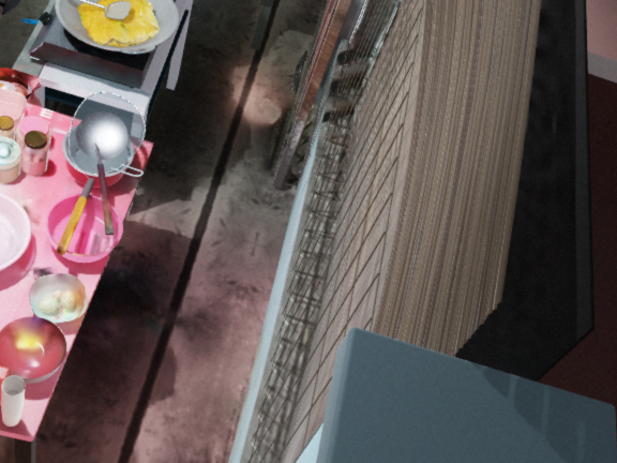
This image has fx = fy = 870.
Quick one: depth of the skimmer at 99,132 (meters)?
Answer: The distance between the lens and the skimmer at 99,132 is 2.63 metres.
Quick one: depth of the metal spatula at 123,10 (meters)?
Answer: The distance between the lens and the metal spatula at 123,10 is 2.77 metres.
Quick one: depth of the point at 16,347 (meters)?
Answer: The distance between the lens and the point at 16,347 is 2.25 metres.
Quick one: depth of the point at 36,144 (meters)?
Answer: The distance between the lens and the point at 36,144 is 2.49 metres.
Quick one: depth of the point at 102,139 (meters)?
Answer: The distance between the lens and the point at 102,139 is 2.63 metres.
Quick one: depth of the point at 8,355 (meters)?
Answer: The distance between the lens and the point at 8,355 is 2.21 metres.
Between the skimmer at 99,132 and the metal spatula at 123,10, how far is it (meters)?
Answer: Measured point to point, the metal spatula at 123,10 and the skimmer at 99,132 are 0.43 metres apart.
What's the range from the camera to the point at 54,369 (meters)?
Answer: The camera sees the point at 54,369 at a depth of 2.21 metres.
